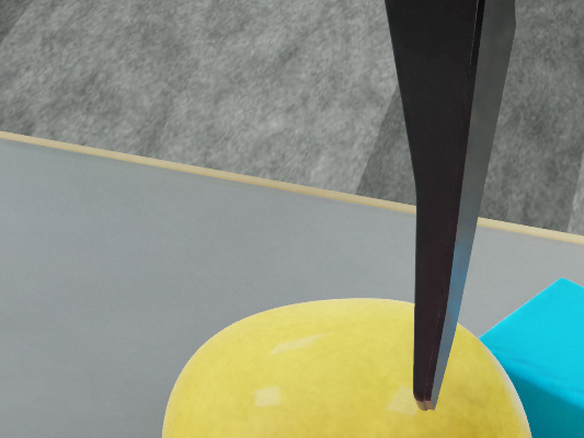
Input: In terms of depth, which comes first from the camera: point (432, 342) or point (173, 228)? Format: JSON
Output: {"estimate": "point (432, 342)"}
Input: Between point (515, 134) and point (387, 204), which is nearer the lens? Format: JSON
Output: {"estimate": "point (387, 204)"}
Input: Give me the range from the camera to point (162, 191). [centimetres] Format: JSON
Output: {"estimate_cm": 60.6}
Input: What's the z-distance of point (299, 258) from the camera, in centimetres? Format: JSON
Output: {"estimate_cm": 58.3}
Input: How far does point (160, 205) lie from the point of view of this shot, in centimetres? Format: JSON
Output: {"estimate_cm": 60.0}
